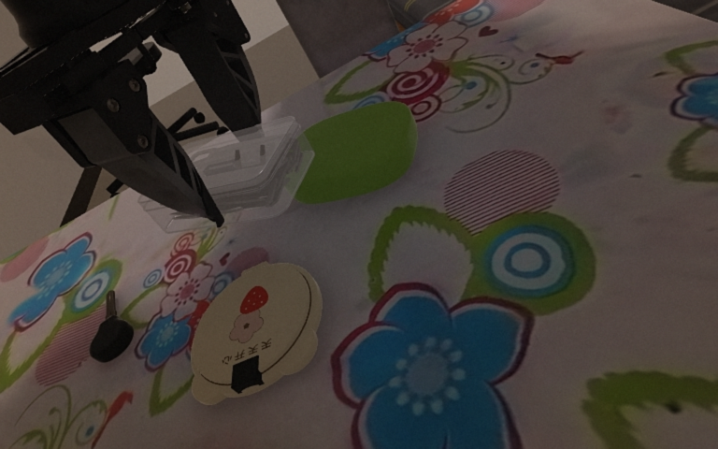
How far away does the cream cartoon compact located at <249, 325> sit from the point where this was shot?
Roughly 255 millimetres.

Tell me: the black car key located at <106, 342> or the spot at <125, 147>, which is nearer the camera?
That would be the spot at <125, 147>.

Find how much deeper the spot at <312, 8> is than the spot at <347, 157> in this image.
Around 178 millimetres, I think.

